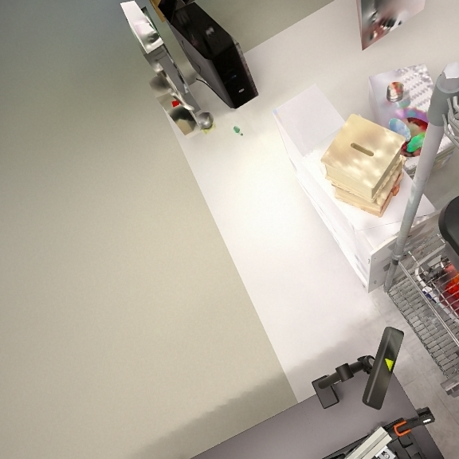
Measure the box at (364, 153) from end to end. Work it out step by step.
Physical size: about 20.1 cm
Endpoints: (345, 189), (380, 125)
Size in the image = sqrt((380 - 345)^2 + (189 - 125)^2) = 73 px
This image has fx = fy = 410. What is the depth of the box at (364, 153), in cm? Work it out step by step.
Depth = focal length * physical size / size in the image = 410 * 20.1 / 73 = 112.9 cm
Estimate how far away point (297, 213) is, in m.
2.214
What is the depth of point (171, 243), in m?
2.360
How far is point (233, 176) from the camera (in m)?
2.388
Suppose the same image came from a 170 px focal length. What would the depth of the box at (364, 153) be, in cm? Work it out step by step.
Depth = focal length * physical size / size in the image = 170 * 20.1 / 73 = 46.8 cm
